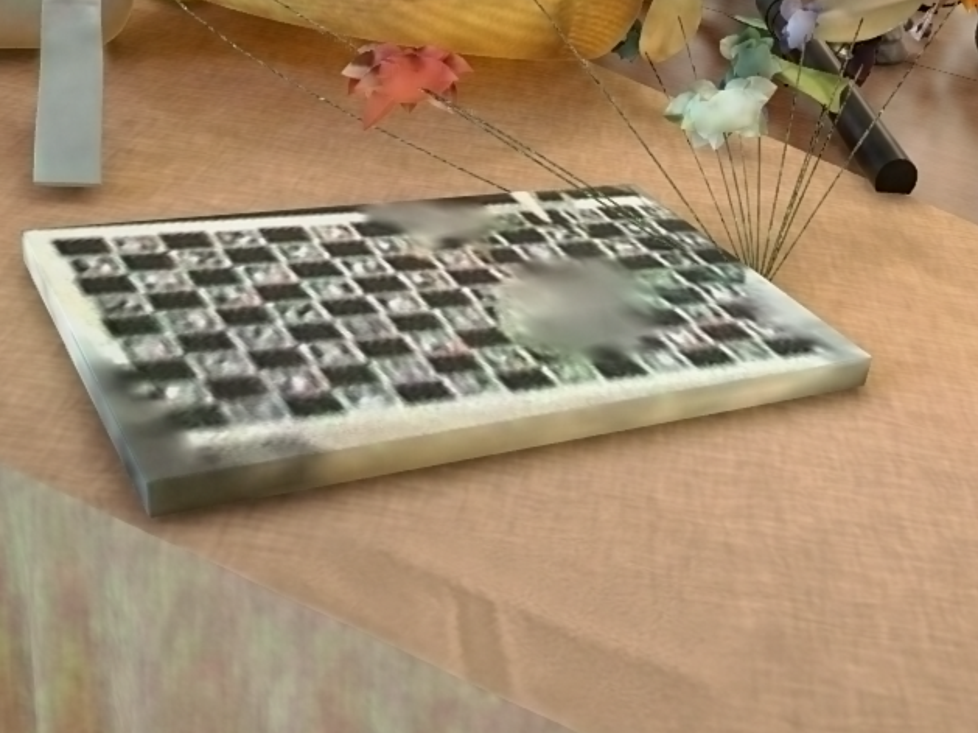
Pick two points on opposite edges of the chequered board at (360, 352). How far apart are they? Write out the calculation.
Actual size ≈ 29.5 cm
Endpoints: (79, 374), (819, 317)
Size in pixels = √((819 - 79)² + (374 - 317)²) = 742 px
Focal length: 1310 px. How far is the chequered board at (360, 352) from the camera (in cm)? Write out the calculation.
Depth = focal length × actual size / size in pixels = 1310 × 29.5 / 742 = 52.1 cm
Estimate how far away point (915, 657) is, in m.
0.40
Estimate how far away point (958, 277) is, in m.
0.67
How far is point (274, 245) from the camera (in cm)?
54.5
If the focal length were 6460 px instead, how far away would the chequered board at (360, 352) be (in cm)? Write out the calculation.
Depth = focal length × actual size / size in pixels = 6460 × 29.5 / 742 = 256.8 cm
